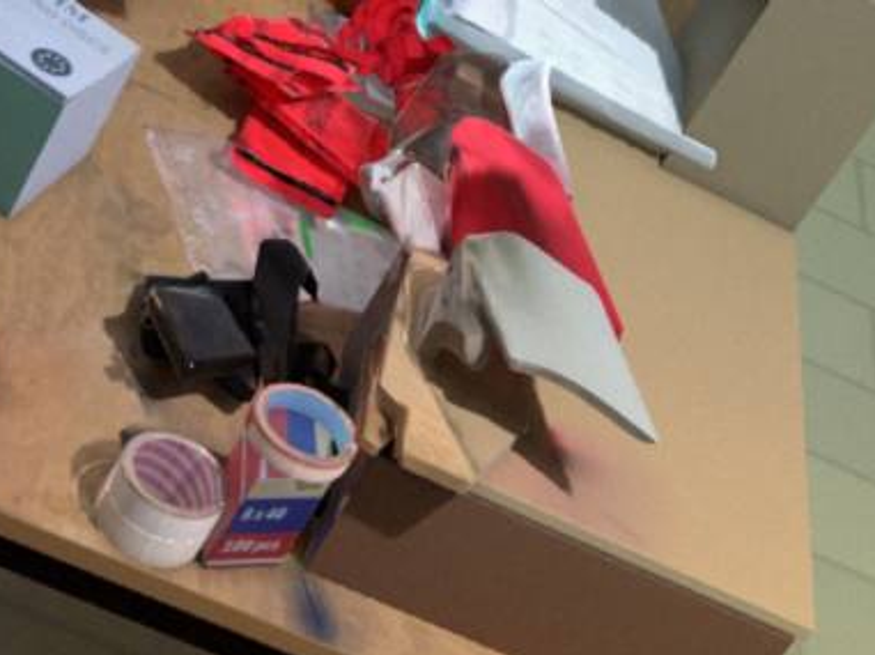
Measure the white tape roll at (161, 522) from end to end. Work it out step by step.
Physical size ≈ 10.8 cm
Edge pixels: (130, 555), (194, 441)
Apparent size = √((194 − 130)² + (555 − 441)²) = 131 px
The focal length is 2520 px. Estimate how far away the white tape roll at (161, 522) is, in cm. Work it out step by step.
Distance = focal length × physical size / apparent size = 2520 × 10.8 / 131 = 207.8 cm
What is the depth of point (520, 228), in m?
2.166
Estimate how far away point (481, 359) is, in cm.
202.1
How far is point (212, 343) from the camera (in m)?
2.130
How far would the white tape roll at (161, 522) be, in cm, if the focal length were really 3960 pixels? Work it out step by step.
Distance = focal length × physical size / apparent size = 3960 × 10.8 / 131 = 326.5 cm
